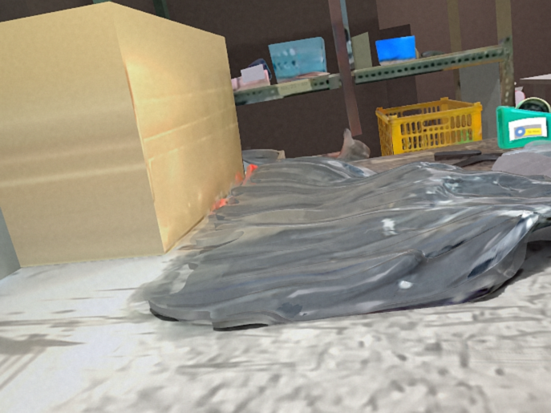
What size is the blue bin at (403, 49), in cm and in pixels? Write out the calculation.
Real span ≈ 10.8 cm
Opposite edges: (377, 53), (415, 46)
Apparent span = √((415 - 377)² + (53 - 46)²) = 39 px
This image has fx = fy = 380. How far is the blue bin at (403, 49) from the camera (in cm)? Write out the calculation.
Depth = focal length · real span / apparent span = 380 · 10.8 / 39 = 105.2 cm
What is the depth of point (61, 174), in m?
0.670
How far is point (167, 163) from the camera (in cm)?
72.3
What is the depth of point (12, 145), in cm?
66.3
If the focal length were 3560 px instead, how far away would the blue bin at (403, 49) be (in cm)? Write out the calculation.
Depth = focal length · real span / apparent span = 3560 · 10.8 / 39 = 985.8 cm
